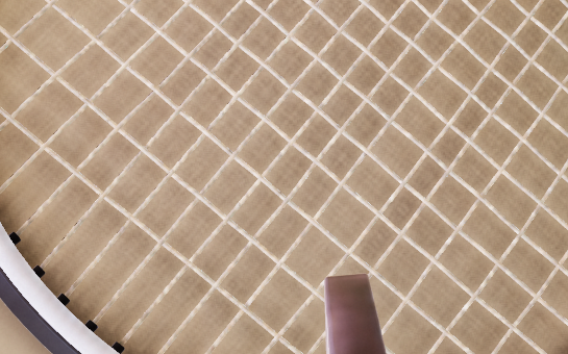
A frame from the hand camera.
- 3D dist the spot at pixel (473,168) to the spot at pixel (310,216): 6 cm
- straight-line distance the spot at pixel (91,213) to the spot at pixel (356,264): 9 cm
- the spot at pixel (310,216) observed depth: 33 cm
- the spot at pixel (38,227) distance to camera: 31 cm
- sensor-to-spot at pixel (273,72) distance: 32 cm
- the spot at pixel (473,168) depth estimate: 34 cm
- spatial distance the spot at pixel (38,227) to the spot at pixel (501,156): 15 cm
